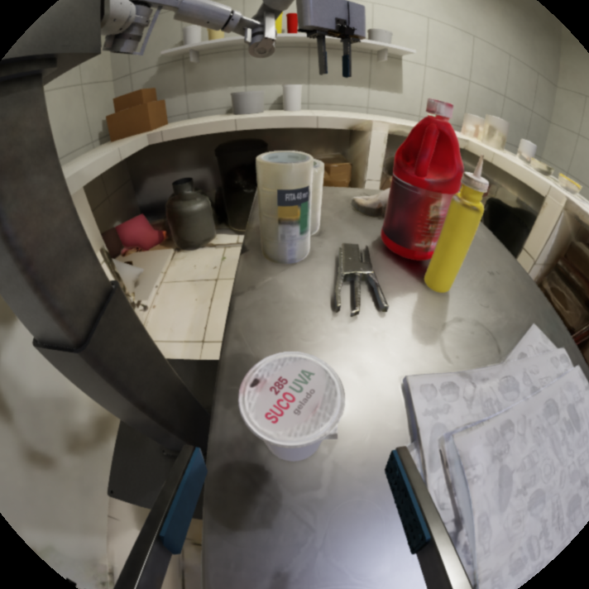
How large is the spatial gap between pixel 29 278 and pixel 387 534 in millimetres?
451

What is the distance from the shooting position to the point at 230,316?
373 mm

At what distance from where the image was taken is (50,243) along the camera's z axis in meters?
0.195

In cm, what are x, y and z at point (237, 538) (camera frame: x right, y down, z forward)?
(-5.6, 23.7, 16.6)

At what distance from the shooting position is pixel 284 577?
136 millimetres

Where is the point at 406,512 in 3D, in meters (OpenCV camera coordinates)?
(0.046, 0.092, 0.073)

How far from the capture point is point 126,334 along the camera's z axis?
350mm

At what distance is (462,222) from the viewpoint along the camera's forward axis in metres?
0.307

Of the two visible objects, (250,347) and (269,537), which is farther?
(250,347)

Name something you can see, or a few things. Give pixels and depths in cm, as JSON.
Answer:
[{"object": "sealed drink cup", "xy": [299, 416], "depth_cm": 16.0}, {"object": "yellow squeeze bottle", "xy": [439, 265], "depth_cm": 37.2}, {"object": "white nozzle cap", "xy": [478, 185], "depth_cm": 26.6}]

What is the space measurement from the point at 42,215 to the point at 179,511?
1.013 ft

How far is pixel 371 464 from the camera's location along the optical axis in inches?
8.78

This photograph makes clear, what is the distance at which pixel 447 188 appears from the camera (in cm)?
35.0

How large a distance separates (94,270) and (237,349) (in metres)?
0.235

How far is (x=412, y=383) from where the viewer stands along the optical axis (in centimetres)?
27.8

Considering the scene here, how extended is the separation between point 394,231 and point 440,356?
0.251 meters

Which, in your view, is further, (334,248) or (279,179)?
(334,248)

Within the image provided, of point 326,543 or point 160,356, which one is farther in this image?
point 160,356
